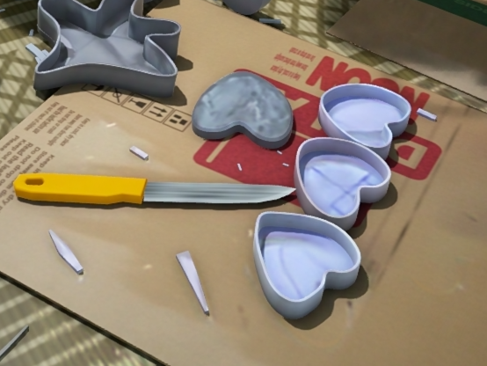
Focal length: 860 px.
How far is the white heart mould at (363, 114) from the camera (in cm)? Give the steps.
Actual size ~ 7.7 cm
Endpoints: (320, 97), (402, 131)
Size in the image = sqrt((402 - 320)**2 + (131 - 97)**2) = 89 px
Depth = focal length * actual size / size in the image = 860 * 7.7 / 89 = 74.4 cm
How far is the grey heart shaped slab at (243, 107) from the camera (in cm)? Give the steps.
Actual size ~ 8.5 cm
Endpoints: (197, 100), (292, 115)
Size in the image = sqrt((292 - 197)**2 + (115 - 100)**2) = 96 px
Depth = focal length * actual size / size in the image = 860 * 8.5 / 96 = 76.1 cm
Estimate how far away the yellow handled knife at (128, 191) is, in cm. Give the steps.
Actual size ~ 20.8 cm
Endpoints: (13, 185), (275, 199)
Size in the image = sqrt((275 - 13)**2 + (199 - 185)**2) = 262 px
Depth = focal length * actual size / size in the image = 860 * 20.8 / 262 = 68.3 cm
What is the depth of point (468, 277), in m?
0.642
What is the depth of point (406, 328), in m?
0.606
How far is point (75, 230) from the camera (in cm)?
66.3
